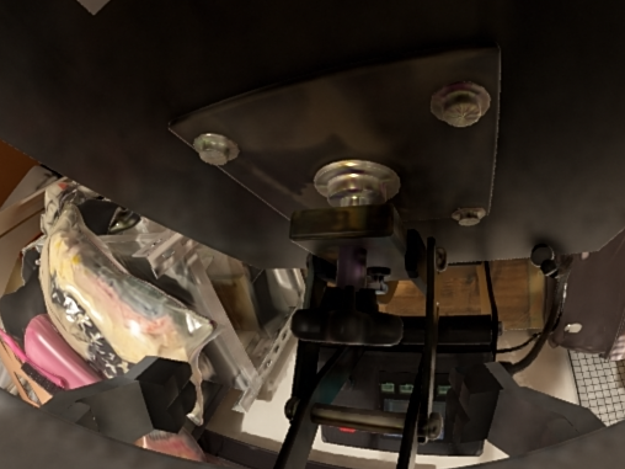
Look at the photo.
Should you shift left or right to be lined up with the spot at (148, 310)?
left
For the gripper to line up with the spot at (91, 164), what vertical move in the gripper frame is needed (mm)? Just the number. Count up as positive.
77
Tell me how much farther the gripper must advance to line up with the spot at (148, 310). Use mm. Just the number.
176
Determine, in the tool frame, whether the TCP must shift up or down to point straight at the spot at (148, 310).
down
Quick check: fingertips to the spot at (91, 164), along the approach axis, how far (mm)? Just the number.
74
